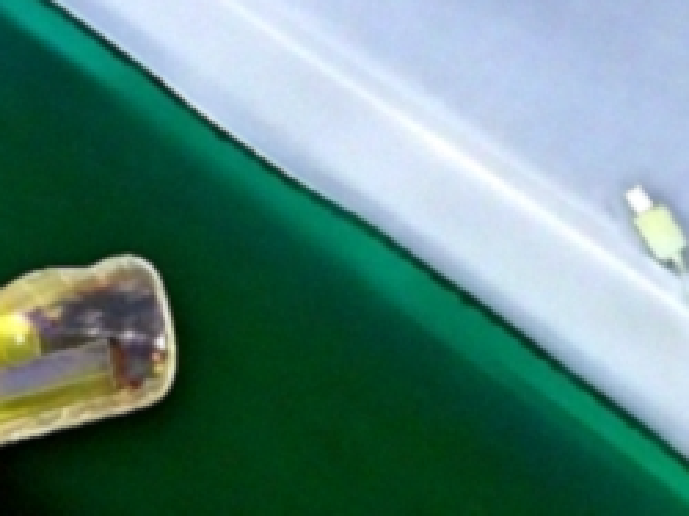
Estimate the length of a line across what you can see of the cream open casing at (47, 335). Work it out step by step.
Real size ≈ 6.1 cm
Edges: (32, 273), (70, 427)
Size in the image = √((70 - 32)² + (427 - 273)²) = 159 px
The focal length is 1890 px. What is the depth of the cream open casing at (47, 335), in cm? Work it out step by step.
Depth = focal length × real size / size in the image = 1890 × 6.1 / 159 = 72.5 cm
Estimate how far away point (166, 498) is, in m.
0.697
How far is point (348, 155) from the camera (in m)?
0.702
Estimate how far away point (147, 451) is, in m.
0.705
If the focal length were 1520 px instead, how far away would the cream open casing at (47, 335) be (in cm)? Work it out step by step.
Depth = focal length × real size / size in the image = 1520 × 6.1 / 159 = 58.3 cm
